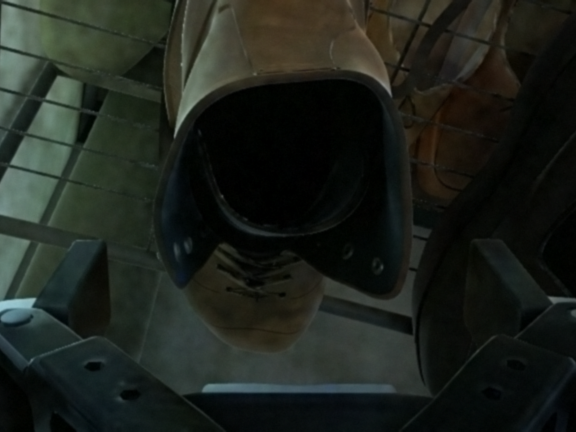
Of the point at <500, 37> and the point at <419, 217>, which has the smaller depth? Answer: The point at <500, 37>.
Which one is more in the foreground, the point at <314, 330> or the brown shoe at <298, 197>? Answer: The brown shoe at <298, 197>.
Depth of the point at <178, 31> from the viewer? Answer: 32.7 cm.
